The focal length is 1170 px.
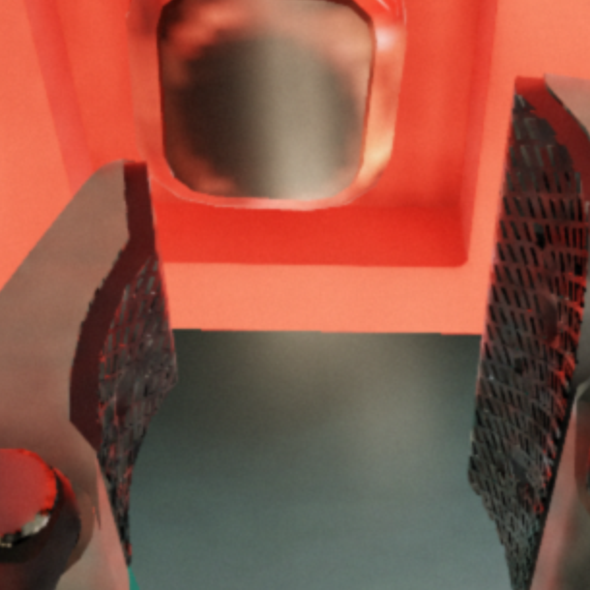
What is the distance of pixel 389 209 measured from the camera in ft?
0.55

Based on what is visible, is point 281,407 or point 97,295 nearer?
point 97,295

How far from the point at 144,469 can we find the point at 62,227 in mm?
138

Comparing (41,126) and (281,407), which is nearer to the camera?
(41,126)

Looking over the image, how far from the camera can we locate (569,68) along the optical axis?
0.436 ft

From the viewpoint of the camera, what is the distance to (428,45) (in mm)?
146

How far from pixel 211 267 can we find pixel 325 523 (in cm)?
11.5

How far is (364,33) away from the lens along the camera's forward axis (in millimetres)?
133

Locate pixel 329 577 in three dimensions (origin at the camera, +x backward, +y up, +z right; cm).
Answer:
(-28.0, -6.7, 0.8)

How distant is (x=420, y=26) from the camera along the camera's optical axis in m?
0.14

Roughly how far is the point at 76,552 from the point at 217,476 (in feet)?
0.52

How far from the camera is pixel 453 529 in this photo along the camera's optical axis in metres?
0.26

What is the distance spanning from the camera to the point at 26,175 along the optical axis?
5.81 inches

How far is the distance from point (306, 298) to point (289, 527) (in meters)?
0.11

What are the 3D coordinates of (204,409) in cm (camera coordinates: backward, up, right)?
(-22.7, -2.2, -1.7)

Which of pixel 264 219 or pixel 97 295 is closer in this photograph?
pixel 97 295

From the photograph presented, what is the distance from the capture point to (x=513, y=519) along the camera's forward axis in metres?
0.13
